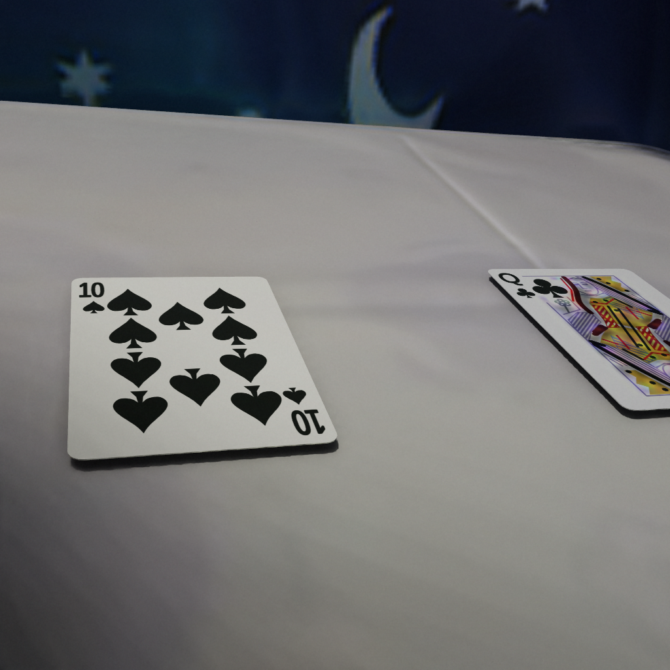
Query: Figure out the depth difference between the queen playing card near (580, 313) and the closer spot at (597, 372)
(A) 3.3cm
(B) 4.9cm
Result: A
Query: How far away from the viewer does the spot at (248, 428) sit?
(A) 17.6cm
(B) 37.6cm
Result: A
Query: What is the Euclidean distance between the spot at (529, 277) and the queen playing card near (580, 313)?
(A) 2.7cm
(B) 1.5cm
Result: A
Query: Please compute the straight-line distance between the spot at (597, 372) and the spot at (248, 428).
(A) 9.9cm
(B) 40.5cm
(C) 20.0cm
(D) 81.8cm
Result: A
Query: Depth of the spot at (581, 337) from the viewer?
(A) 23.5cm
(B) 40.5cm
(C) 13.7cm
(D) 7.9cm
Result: A
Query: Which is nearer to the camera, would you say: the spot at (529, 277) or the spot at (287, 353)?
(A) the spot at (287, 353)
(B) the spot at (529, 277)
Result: A
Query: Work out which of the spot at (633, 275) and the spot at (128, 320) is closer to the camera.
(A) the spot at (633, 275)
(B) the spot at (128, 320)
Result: B
